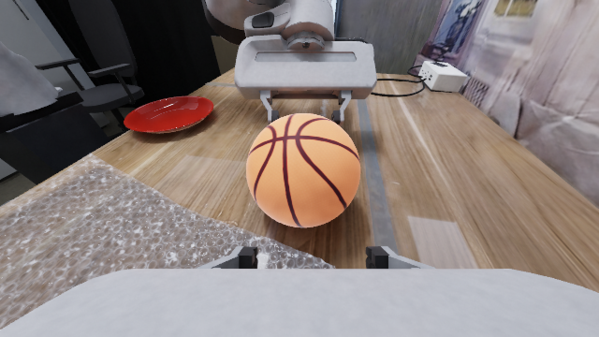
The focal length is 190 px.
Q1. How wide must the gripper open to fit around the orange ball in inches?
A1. 4.0

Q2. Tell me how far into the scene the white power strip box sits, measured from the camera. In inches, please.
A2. 19.9

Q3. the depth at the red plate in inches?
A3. 16.9

